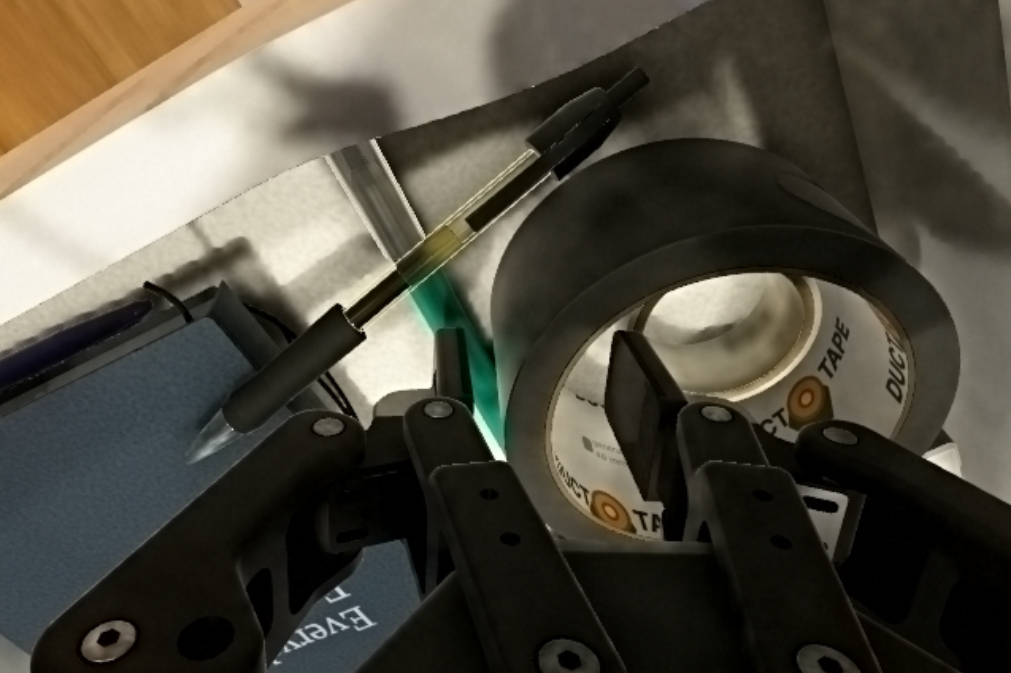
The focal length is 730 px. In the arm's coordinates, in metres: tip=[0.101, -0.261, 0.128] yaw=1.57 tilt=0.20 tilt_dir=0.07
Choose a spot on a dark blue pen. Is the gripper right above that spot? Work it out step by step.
Dark blue pen: pixel (80, 332)
Where the gripper would land: (516, 289)
Gap right in the image ≈ -0.118 m
Gap up in the image ≈ -0.013 m
Image right, in the arm's axes = (cos(yaw), sin(yaw)) = (cos(1.57), sin(1.57)) = (0.001, 1.000)
Image up, in the arm's axes = (-sin(yaw), cos(yaw)) = (-1.000, 0.001)
Move = gap right × image right + gap up × image up = -0.118 × (0.001, 1.000) + (-0.013) × (-1.000, 0.001) = (0.013, -0.118) m
New position = tip + move = (0.101, -0.261) + (0.013, -0.118) = (0.114, -0.379) m
Length of the move = √(0.013² + (-0.118)²) = 0.119 m
Lined up (within 0.02 m)? 0.119 ≥ 0.02, so no
